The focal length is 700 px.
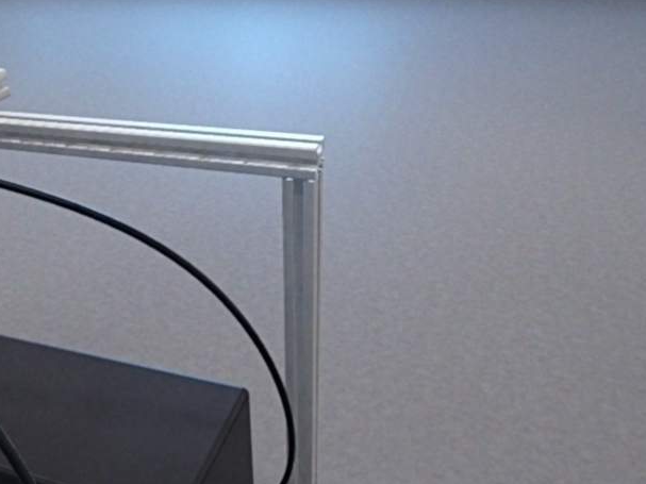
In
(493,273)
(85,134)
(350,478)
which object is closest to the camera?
(85,134)

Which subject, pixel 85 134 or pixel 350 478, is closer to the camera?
pixel 85 134

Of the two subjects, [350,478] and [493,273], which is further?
[493,273]

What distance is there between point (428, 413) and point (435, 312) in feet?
0.886

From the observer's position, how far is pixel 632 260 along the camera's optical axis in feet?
4.915

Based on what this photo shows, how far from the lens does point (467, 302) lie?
134.4 cm

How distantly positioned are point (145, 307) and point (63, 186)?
2.093 ft

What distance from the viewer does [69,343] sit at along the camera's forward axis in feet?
3.886

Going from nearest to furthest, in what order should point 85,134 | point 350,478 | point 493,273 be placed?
point 85,134, point 350,478, point 493,273

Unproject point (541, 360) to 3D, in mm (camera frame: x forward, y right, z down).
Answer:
(1204, 344, 191)

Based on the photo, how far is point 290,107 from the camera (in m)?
2.318

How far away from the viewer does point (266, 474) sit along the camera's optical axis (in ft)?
3.127

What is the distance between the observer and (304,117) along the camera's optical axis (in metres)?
2.235

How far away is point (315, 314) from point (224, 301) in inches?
5.12

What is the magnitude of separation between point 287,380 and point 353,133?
170.8cm

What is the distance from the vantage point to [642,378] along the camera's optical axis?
1.176m

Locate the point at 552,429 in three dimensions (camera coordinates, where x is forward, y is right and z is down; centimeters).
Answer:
(106.4, 32.0, 26.7)

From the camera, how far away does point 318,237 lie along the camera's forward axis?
0.416 meters

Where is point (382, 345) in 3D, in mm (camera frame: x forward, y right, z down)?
(1220, 95, 175)

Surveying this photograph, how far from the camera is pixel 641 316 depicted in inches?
52.17

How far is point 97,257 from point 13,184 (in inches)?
48.40

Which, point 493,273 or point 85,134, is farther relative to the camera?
point 493,273

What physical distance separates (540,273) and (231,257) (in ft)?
1.983
